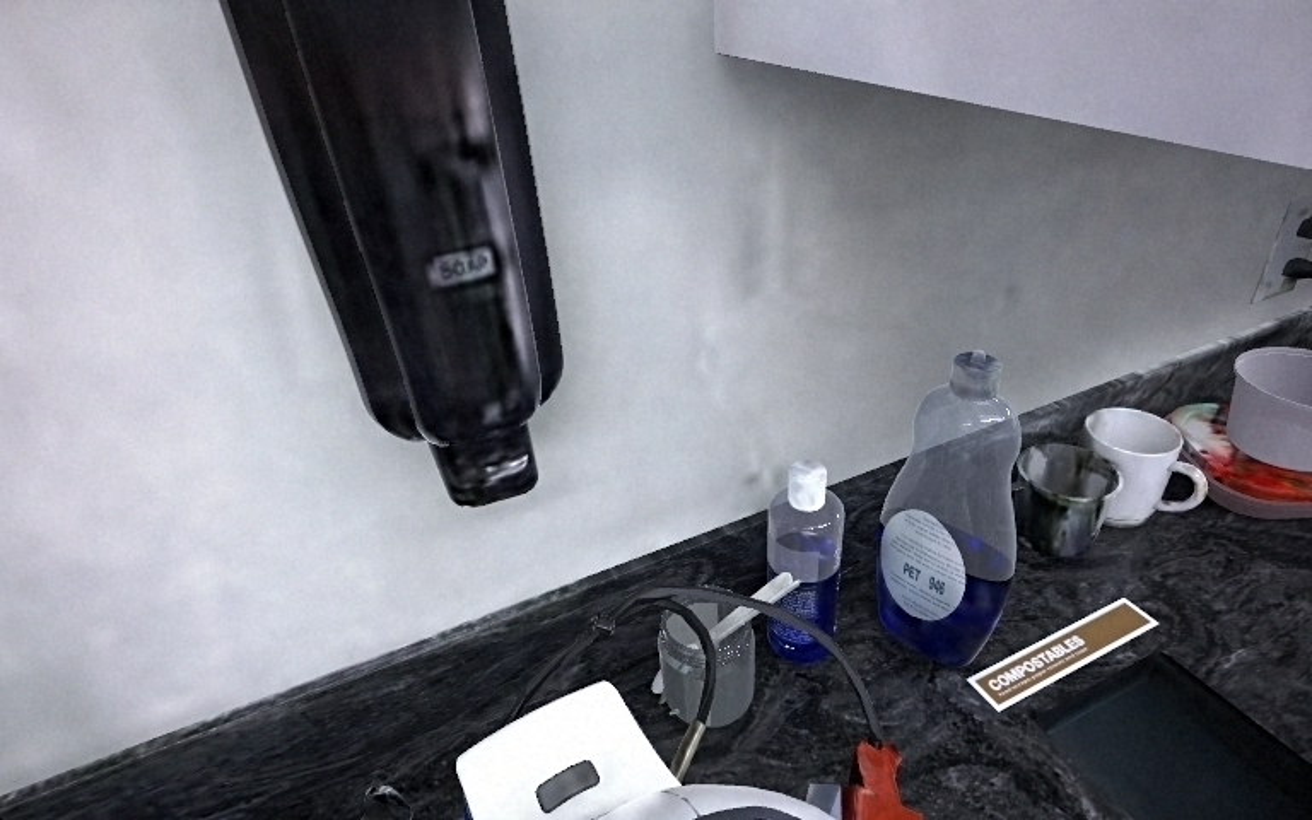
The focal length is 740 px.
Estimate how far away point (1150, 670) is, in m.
0.61
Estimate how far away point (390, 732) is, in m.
0.55
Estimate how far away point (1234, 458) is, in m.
0.72
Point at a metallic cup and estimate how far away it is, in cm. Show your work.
Location: (1063, 487)
Opposite edges: (1031, 549), (1082, 447)
Apparent span = √((1082 - 1031)² + (549 - 447)²) = 114 px
Real span ≈ 10.9 cm
Depth = focal length · real span / apparent span = 740 · 10.9 / 114 = 70.8 cm
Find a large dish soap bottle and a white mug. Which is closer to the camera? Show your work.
Large dish soap bottle: at (928, 607), depth ≈ 58.1 cm
White mug: at (1102, 433), depth ≈ 74.5 cm
Compare the depths: 58.1 < 74.5
Answer: large dish soap bottle
